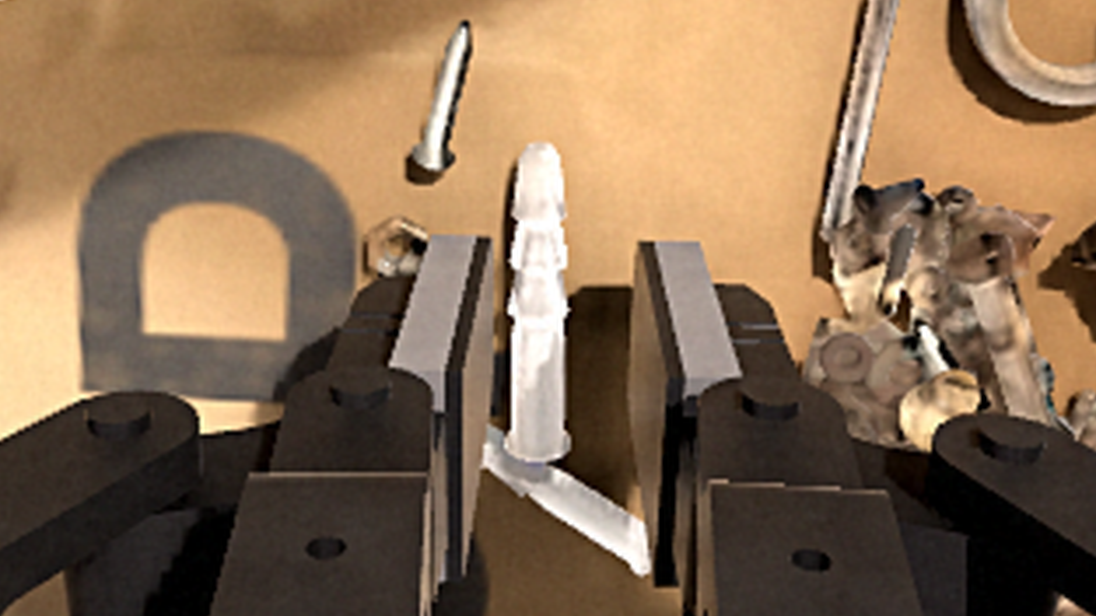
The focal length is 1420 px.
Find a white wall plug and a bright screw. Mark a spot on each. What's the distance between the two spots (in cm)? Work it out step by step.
White wall plug: at (537, 260), depth ≈ 16.5 cm
Bright screw: at (442, 124), depth ≈ 16.0 cm
Difference in the image plane ≈ 1.9 cm
Depth difference = 16.5 - 16.0 = 0.5 cm
Straight-line distance = √(difference in the image plane² + depth difference²) = √(1.9² + 0.5²) = 2.0 cm
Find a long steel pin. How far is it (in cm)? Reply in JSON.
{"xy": [870, 40], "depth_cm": 15.8}
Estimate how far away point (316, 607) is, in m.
0.082
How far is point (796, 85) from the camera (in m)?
0.163
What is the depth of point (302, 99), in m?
0.163
